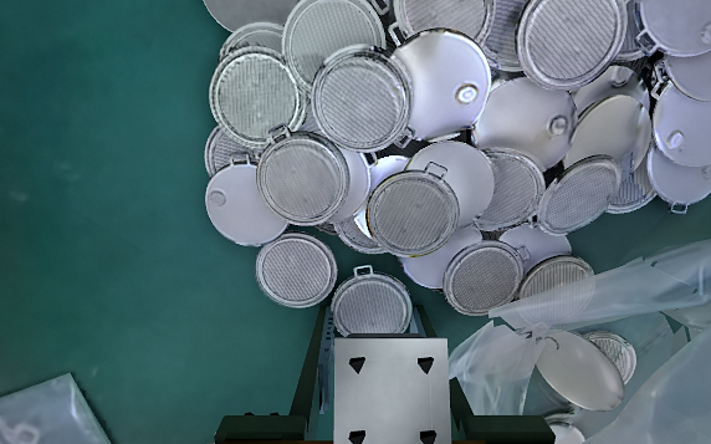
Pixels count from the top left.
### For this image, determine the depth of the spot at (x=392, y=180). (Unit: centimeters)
15.3cm

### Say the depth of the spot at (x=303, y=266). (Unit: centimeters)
17.9cm

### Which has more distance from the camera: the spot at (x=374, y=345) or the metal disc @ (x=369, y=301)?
the metal disc @ (x=369, y=301)

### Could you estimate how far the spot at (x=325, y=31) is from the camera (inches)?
5.3in

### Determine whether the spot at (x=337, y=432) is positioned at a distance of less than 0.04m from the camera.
no

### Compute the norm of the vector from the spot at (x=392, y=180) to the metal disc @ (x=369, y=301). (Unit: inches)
2.5in

